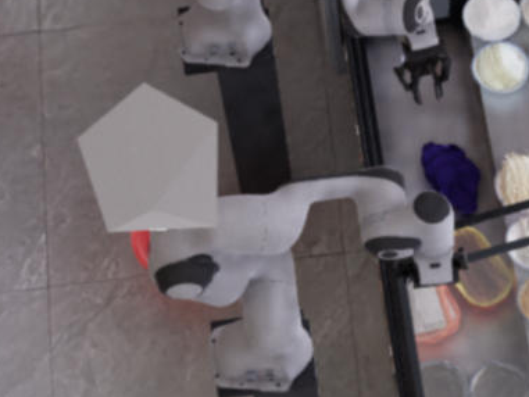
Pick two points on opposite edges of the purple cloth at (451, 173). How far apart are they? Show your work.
Real size: about 19.0 cm
Edge pixels: (427, 144), (477, 204)
Size in the image = sqrt((477 - 427)^2 + (204 - 144)^2) = 78 px
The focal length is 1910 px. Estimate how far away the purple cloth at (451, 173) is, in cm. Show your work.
Depth = focal length * real size / size in the image = 1910 * 19.0 / 78 = 465.3 cm
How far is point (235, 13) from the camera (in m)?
4.32
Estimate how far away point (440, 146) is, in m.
4.56
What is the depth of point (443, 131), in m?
4.61
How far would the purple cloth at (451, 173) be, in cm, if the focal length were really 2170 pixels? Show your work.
Depth = focal length * real size / size in the image = 2170 * 19.0 / 78 = 528.6 cm
